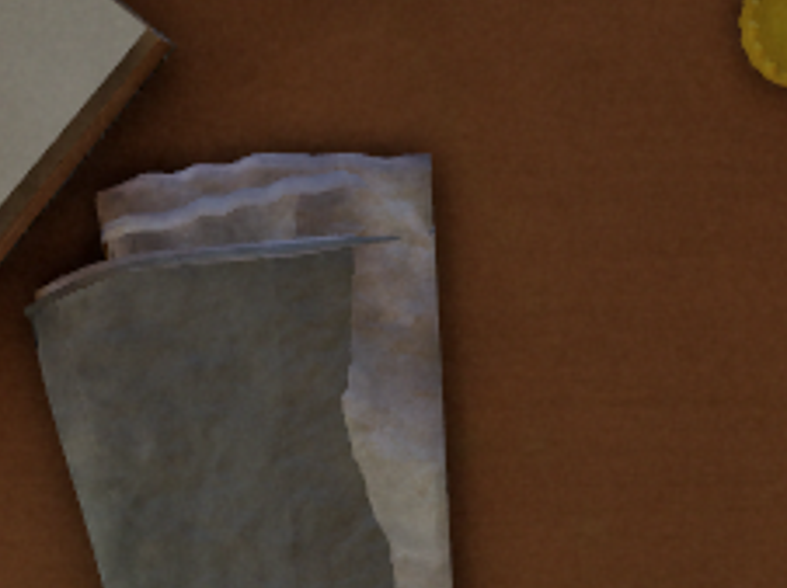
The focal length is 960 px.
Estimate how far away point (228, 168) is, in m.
0.223
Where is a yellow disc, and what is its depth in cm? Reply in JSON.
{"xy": [781, 33], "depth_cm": 23.3}
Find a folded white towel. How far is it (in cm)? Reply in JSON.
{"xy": [182, 398], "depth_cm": 22.5}
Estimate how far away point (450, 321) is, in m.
0.239
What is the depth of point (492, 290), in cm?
23.9
